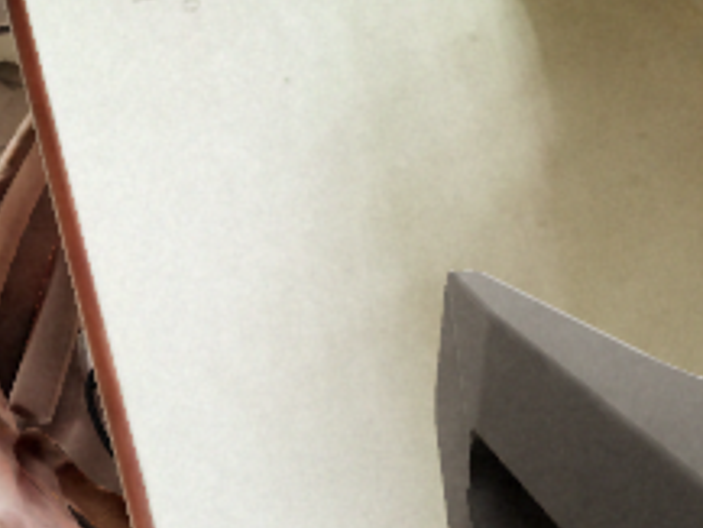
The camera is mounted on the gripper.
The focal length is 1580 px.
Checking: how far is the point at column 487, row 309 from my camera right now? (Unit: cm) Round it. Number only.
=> 11
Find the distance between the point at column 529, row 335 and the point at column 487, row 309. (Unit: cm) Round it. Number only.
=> 1
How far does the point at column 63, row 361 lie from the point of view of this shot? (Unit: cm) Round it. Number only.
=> 73
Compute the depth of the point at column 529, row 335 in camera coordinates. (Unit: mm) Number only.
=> 104
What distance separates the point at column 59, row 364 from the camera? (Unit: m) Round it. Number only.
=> 0.73
